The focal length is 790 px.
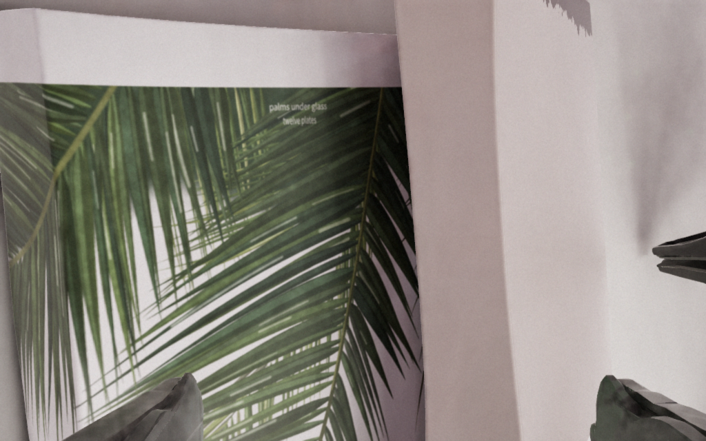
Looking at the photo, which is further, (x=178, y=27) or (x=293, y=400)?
(x=293, y=400)

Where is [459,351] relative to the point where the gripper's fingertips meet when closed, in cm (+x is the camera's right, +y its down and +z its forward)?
(2.6, 1.5, 11.7)

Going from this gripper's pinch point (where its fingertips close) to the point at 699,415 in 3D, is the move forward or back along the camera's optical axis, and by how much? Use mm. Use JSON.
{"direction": "back", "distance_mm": 21}

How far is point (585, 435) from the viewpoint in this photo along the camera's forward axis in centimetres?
31.9

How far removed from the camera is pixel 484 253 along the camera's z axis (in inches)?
9.15

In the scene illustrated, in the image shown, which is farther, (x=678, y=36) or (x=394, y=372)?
(x=678, y=36)

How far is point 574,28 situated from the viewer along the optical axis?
13.18 inches

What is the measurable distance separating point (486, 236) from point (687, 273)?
0.883 feet

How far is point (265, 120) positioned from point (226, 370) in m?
0.078

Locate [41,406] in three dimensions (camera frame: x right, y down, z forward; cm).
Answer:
(-8.8, 5.3, 22.3)

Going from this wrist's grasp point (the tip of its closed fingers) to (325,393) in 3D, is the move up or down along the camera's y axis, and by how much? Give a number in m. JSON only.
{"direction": "down", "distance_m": 0.033}

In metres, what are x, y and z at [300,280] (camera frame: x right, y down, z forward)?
(-0.017, 0.019, 0.255)

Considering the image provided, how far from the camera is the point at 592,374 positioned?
336 mm

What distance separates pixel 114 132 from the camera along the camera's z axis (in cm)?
21.2

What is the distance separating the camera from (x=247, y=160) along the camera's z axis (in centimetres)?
24.2

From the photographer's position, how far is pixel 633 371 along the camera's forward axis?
478 mm

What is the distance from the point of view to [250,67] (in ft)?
0.795

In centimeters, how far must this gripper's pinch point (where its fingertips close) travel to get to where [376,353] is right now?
15.6

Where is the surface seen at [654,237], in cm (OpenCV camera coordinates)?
(18.9, 1.1, 49.3)

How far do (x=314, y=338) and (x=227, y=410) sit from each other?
3.8cm

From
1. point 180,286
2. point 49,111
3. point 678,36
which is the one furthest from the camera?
point 678,36

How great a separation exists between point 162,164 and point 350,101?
0.075 meters

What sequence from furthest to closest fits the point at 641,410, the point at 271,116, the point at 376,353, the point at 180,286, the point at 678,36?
the point at 678,36 → the point at 376,353 → the point at 271,116 → the point at 180,286 → the point at 641,410

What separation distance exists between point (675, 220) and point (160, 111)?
1.286 ft

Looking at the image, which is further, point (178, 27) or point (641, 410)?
point (178, 27)

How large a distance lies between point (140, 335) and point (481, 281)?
0.325 ft

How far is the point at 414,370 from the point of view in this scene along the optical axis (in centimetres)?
28.8
